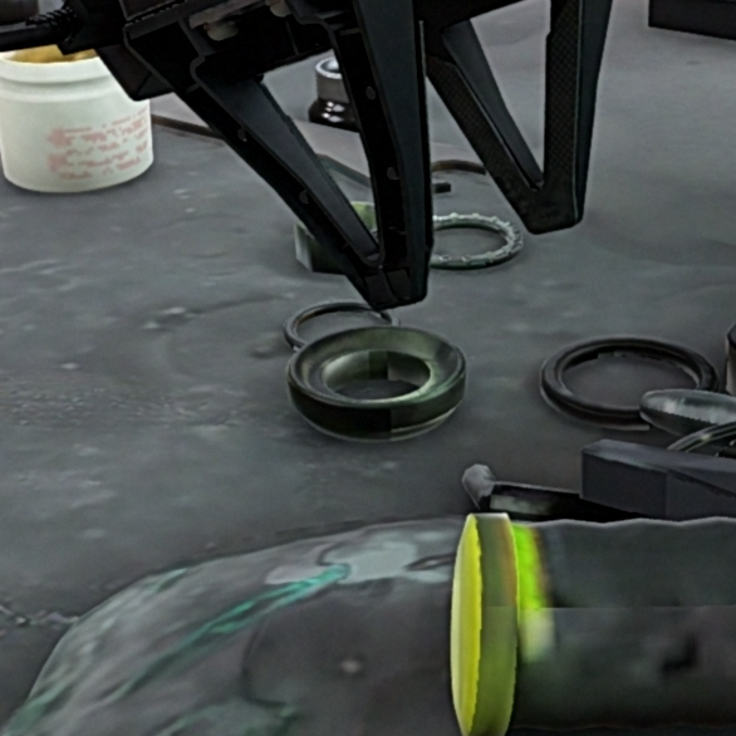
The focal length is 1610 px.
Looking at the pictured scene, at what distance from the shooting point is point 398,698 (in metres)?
0.258

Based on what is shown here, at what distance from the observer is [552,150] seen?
387mm

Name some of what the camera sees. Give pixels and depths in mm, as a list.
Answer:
- dark ring [585, 407]: 393 mm

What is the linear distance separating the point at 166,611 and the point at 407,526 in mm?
48

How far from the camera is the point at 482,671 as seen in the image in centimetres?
22.4

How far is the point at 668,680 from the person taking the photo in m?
0.227

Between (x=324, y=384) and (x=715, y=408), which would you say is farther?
(x=324, y=384)

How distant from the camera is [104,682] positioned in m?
0.275

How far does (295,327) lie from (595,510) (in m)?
0.131

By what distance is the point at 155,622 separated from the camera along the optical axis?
0.285 m

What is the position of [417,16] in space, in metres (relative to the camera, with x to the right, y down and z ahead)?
(0.013, -0.089, 0.405)

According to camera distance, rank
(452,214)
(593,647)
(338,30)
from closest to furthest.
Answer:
(593,647) < (338,30) < (452,214)

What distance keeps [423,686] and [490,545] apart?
40 mm

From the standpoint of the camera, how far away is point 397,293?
0.349 meters

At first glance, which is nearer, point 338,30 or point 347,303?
point 338,30

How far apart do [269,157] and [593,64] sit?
3.35 inches

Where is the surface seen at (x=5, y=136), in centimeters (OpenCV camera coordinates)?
(-12.5, -8.0, 55.2)

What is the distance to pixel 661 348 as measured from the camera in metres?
0.420
